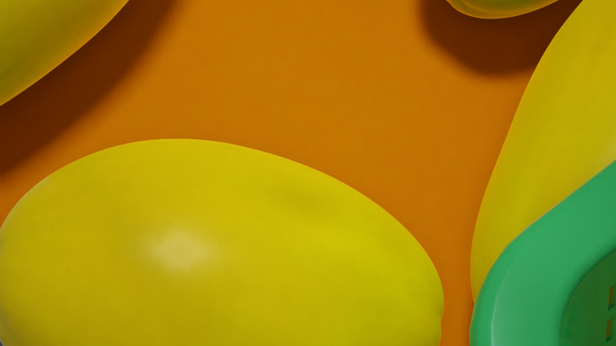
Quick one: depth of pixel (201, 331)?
572 mm.
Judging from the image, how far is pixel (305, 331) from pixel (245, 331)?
15 mm.
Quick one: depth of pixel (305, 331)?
576 mm.
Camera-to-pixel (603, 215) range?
553 mm.
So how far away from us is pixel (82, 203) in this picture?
583 mm.
